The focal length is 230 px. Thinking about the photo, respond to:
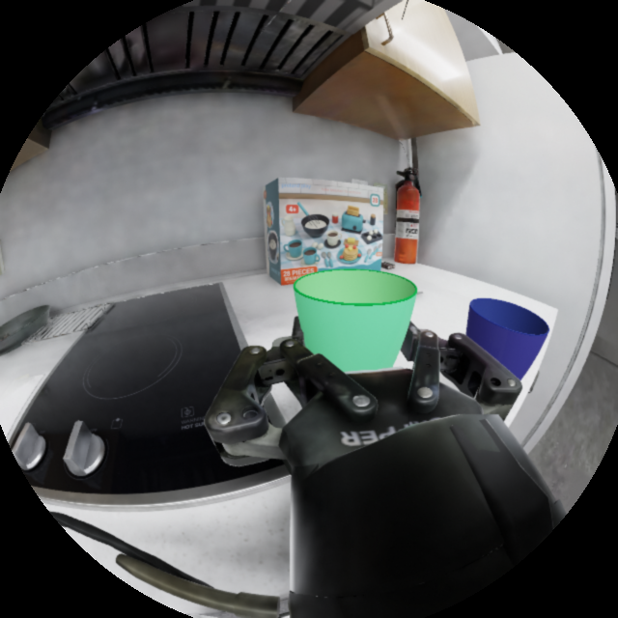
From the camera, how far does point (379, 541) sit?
22mm

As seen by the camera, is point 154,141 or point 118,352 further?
point 154,141

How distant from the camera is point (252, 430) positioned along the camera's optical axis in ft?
0.230

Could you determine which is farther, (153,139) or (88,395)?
(153,139)

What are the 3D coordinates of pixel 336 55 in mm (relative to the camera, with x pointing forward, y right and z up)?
(268, 60, 553)

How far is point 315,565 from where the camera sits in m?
0.024

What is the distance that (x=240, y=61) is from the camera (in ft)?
0.919

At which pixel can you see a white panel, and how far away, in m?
(530, 438), 0.430 m

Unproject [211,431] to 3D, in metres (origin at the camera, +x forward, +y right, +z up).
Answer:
(0.067, -0.034, -0.043)

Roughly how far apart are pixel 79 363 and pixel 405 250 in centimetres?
89.3

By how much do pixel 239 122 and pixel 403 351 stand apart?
0.679 meters

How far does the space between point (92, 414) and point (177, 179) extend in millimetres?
561

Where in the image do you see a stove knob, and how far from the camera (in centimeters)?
(93, 443), 9.2 centimeters

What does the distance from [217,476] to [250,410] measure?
0.241 ft

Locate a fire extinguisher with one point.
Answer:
(410, 222)

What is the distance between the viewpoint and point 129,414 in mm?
134

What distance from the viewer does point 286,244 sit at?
0.469m

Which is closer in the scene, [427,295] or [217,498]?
[217,498]

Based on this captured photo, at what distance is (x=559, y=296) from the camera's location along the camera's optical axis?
36.0 cm

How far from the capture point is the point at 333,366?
0.307 ft
